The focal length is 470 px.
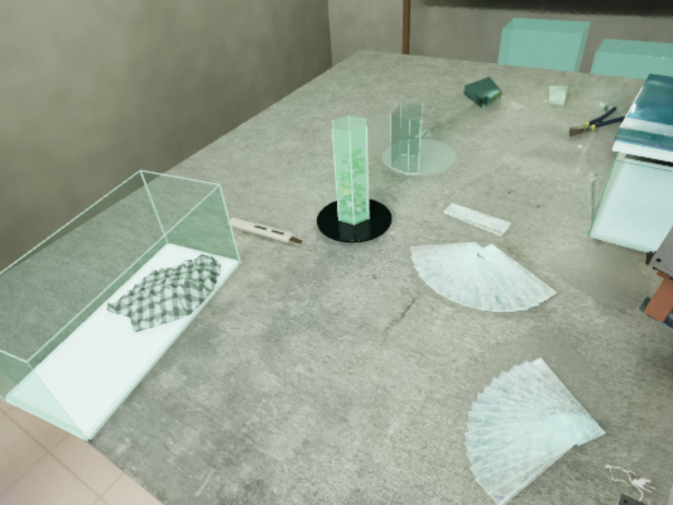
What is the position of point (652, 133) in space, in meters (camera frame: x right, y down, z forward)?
(0.604, -0.228, 0.934)

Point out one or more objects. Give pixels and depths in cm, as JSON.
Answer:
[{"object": "dark teal panel", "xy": [667, 107], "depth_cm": 101.0}, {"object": "black round disc", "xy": [366, 231], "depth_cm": 107.5}, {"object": "glass tank", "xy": [76, 303], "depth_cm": 88.8}, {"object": "glass vase", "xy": [357, 201], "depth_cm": 106.4}, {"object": "pale glass fan", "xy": [481, 273], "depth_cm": 93.6}]

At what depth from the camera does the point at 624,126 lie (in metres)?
0.961

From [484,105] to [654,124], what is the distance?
0.636 m

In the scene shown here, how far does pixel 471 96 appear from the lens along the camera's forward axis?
158.5 cm

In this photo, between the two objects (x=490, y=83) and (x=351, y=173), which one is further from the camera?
(x=490, y=83)

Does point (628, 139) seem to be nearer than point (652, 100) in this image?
Yes

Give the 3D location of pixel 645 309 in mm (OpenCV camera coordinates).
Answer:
(440, 82, 694)

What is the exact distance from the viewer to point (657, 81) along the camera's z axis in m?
1.114

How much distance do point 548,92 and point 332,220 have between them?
3.144 feet

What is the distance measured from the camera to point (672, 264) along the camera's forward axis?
2.032 feet

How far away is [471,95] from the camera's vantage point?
5.196ft

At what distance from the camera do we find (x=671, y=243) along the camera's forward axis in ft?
2.036

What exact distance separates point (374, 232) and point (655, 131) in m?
0.575

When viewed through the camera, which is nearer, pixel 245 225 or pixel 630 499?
pixel 630 499

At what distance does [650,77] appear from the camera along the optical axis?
113.3 cm

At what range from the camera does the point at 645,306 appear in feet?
2.318

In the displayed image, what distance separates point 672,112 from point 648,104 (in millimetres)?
54
